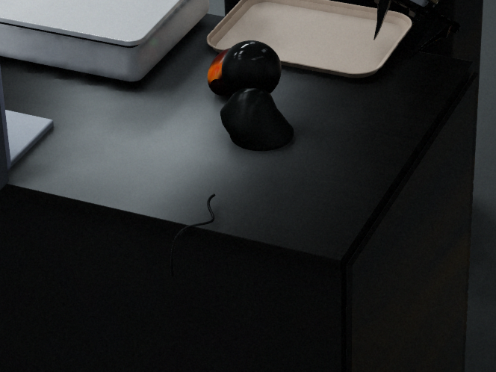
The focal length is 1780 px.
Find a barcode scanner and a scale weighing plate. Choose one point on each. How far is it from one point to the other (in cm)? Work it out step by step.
Barcode scanner: pixel (242, 112), depth ≈ 289.7 cm
Scale weighing plate: pixel (115, 5), depth ≈ 315.6 cm
Offset in the image plane ≈ 29.3 cm
Depth offset = 315.6 - 289.7 = 25.9 cm
Straight-line distance = √(offset in the image plane² + depth offset²) = √(29.3² + 25.9²) = 39.1 cm
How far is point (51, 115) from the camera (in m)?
3.039
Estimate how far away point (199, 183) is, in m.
2.839
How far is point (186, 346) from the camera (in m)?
2.896
